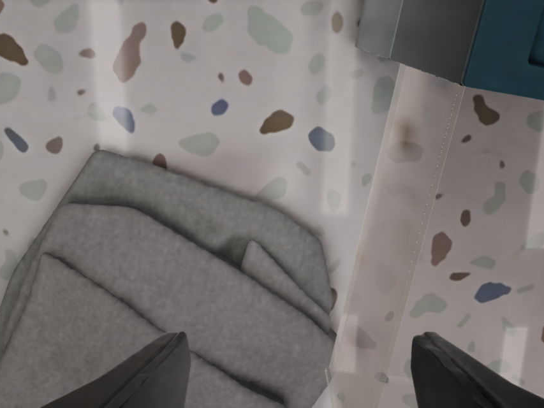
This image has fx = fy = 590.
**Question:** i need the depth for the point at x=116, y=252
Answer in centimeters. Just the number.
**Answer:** 30.3

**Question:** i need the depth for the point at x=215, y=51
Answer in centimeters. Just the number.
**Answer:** 29.8

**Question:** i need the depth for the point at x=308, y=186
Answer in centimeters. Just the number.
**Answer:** 32.2

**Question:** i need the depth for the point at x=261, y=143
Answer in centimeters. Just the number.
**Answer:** 31.4

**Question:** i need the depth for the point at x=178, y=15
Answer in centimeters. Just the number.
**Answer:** 29.2

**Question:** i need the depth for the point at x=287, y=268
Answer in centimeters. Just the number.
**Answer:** 32.3

